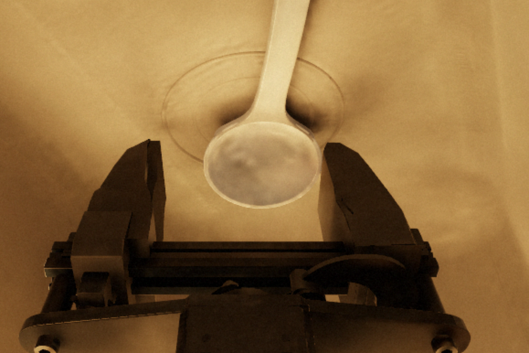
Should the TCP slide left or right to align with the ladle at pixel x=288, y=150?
right
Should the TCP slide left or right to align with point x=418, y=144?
right
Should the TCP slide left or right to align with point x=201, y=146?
left
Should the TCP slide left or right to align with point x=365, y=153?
right
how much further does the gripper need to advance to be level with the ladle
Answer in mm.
8
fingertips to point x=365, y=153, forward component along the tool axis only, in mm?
15
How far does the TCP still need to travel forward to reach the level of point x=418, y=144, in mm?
14
